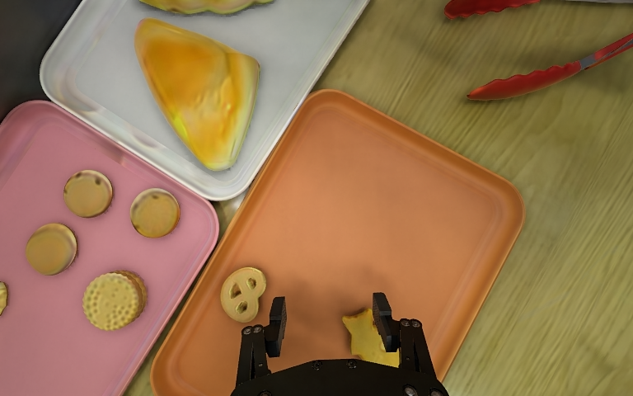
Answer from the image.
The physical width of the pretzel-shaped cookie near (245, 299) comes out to 3.3 centimetres.
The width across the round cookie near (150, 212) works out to 4.3 centimetres.
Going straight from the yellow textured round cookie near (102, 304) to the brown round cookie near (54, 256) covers 6.1 centimetres.
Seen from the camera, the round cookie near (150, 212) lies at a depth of 21.1 centimetres.
